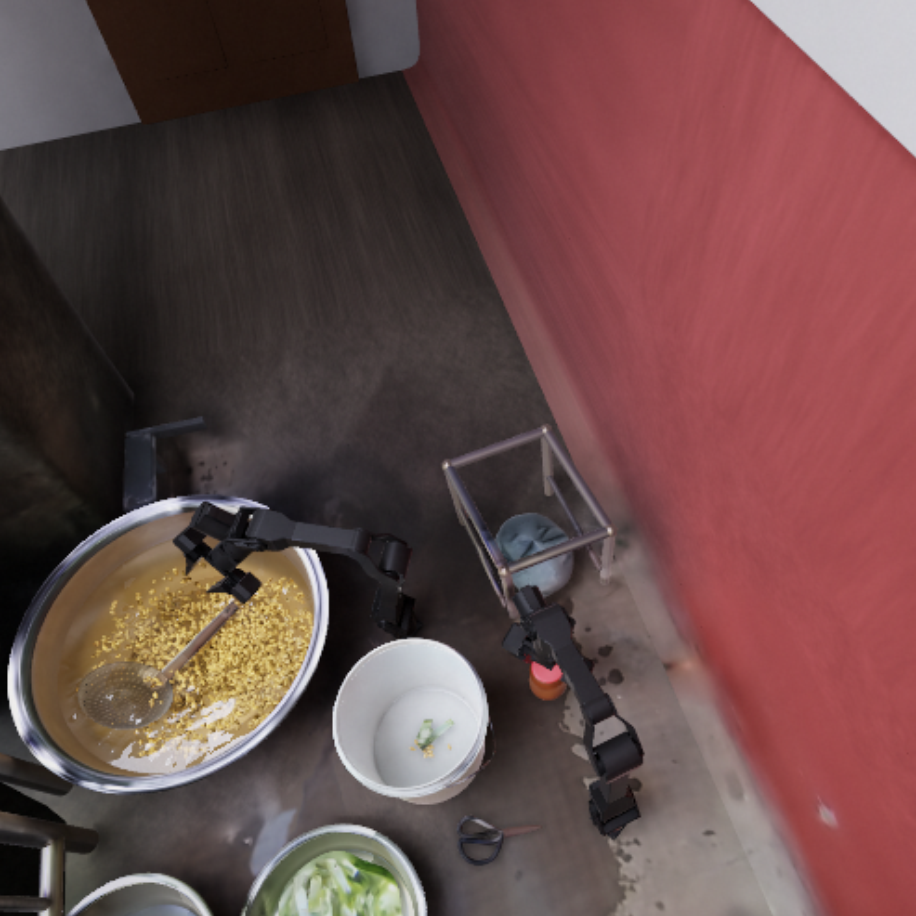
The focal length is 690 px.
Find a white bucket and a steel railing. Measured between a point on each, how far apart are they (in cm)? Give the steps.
White bucket: at (389, 703), depth ≈ 153.8 cm
Steel railing: at (52, 842), depth ≈ 129.8 cm
Gap in the image plane ≈ 62.5 cm
Depth gap = 153.8 − 129.8 = 24.0 cm
Distance = √(gap in the image plane² + depth gap²) = √(62.5² + 24.0²) = 66.9 cm
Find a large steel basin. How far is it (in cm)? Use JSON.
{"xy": [82, 562], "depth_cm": 155.5}
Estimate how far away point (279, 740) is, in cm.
152.8
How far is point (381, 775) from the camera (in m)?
1.470
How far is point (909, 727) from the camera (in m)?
0.931
